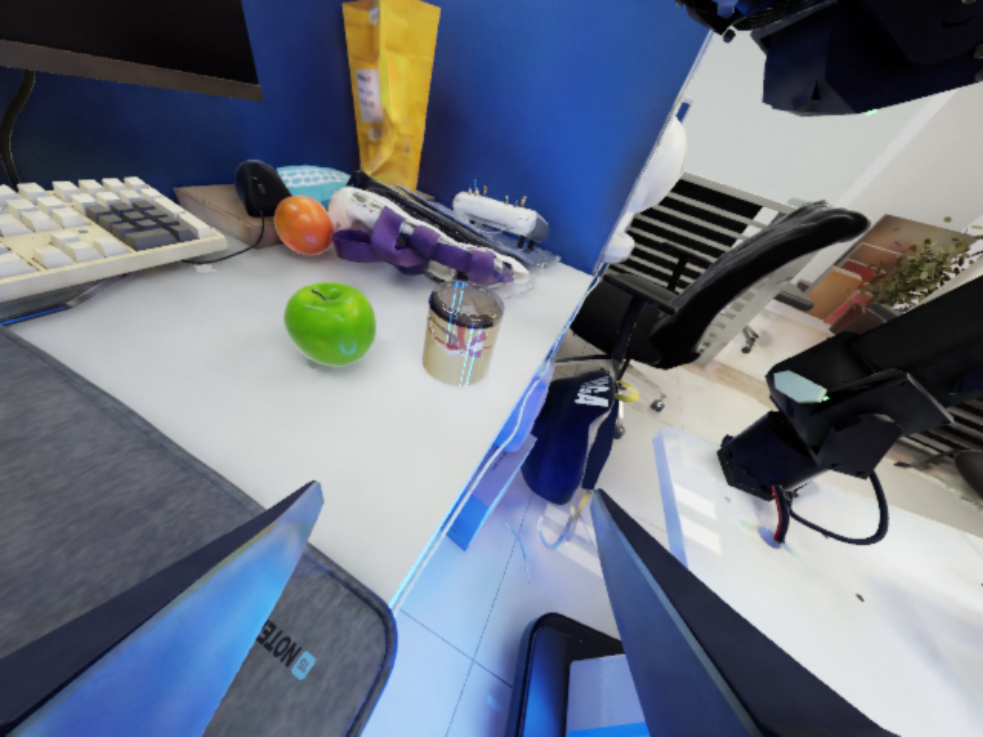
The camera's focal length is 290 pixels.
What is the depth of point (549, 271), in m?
0.629
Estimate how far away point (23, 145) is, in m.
0.323
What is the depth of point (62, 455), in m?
0.173
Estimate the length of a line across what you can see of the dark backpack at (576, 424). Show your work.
Real size ≈ 46.9 cm
Edges: (541, 497), (603, 371)
Size in the image = √((603 - 541)² + (497 - 371)²) = 140 px
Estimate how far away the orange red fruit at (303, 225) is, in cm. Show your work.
Real size ≈ 7.5 cm
Edges: (285, 244), (323, 207)
Size in the image = √((323 - 285)² + (244 - 207)²) = 53 px
Depth = focal length · real size / size in the image = 290 · 7.5 / 53 = 41.0 cm
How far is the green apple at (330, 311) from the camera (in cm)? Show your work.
Real size ≈ 8.0 cm
Edges: (330, 282), (330, 365)
Size in the image = 365 - 282 = 83 px
Depth = focal length · real size / size in the image = 290 · 8.0 / 83 = 28.0 cm
